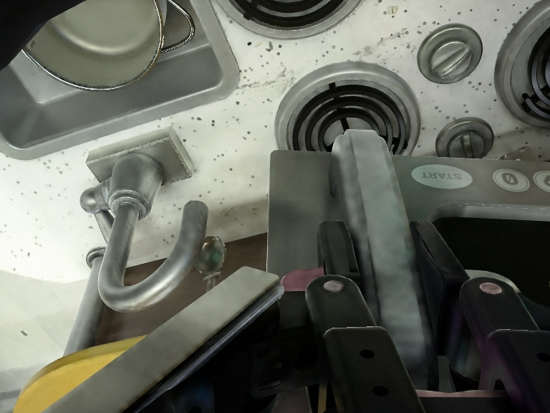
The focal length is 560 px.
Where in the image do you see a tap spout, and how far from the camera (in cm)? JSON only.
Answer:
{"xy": [117, 295], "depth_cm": 40.0}

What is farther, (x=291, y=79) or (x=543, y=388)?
(x=291, y=79)

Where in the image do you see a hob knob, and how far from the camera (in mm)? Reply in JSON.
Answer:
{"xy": [467, 145], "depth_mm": 511}

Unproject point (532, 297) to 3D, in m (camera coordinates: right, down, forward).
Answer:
(0.088, 0.031, 0.190)

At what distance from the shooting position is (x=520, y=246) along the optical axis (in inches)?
8.19

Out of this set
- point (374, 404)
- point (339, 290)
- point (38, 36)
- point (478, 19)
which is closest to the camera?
point (374, 404)

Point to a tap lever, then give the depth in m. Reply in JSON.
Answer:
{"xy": [93, 205], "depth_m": 0.520}

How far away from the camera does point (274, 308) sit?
0.115 meters

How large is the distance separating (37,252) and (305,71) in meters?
0.377

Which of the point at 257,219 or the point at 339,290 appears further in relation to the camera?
the point at 257,219

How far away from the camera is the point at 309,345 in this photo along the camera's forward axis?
11.9 centimetres

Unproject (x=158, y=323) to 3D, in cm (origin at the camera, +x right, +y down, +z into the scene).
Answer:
(-11.9, 12.0, 57.1)

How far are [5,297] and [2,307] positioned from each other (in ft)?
0.169

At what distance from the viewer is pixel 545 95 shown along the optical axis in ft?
1.571

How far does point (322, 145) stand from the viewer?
515 millimetres

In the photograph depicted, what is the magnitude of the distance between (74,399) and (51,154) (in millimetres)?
506

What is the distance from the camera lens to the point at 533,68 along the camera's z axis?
0.462 meters

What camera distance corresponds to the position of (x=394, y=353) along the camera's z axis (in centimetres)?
9.4

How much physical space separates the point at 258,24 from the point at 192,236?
178 mm

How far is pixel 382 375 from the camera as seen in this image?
8.8cm
